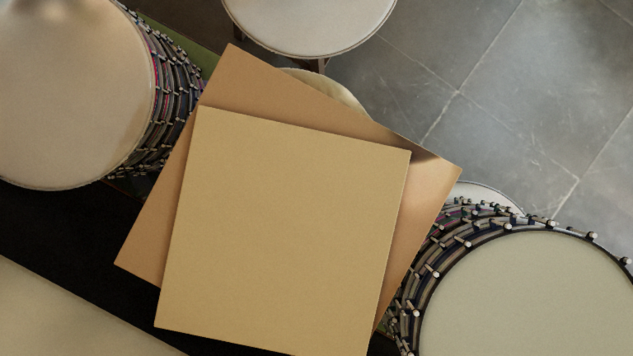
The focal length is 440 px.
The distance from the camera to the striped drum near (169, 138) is 128 centimetres.
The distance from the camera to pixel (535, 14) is 164 centimetres.
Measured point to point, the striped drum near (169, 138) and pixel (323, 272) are 70 centimetres apart.
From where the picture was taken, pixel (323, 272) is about 82 centimetres away.
